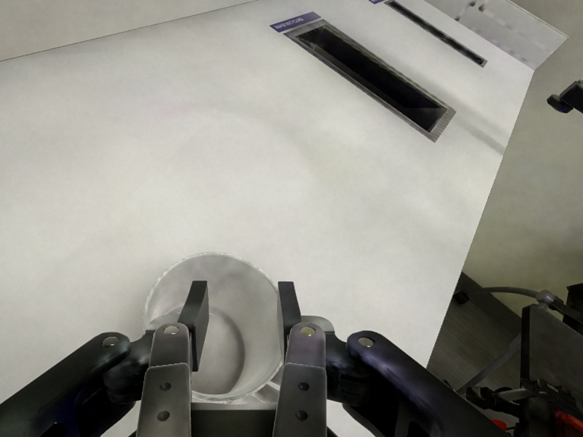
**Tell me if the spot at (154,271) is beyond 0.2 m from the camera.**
yes

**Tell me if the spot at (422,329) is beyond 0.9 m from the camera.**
no

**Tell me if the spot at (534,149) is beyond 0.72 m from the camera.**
yes

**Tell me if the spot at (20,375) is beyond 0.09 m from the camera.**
yes

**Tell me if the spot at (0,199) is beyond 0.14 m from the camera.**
yes

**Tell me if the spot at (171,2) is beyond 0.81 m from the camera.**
no

